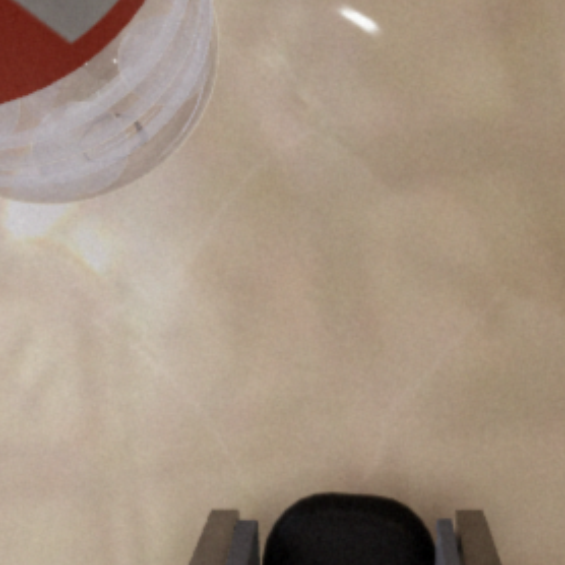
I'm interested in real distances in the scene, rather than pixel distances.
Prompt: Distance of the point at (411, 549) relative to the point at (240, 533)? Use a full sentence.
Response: A straight line from the point at (240, 533) to the point at (411, 549) would be 2.6 cm long.

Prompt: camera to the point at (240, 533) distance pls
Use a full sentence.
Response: The image puts the point at (240, 533) at a depth of 11.1 cm.

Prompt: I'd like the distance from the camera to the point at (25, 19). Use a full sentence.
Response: From where the picture was taken, the point at (25, 19) is about 9.1 cm away.

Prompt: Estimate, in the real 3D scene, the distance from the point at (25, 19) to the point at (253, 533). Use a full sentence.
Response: A string stretched from the point at (25, 19) to the point at (253, 533) would measure 7.4 cm.

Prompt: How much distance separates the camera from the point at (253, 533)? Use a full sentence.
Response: From the viewpoint of this photo, the point at (253, 533) is 11.1 cm away.

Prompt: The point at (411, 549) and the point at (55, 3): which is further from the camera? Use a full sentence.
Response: Of the point at (411, 549) and the point at (55, 3), the one with the larger depth is the point at (411, 549).

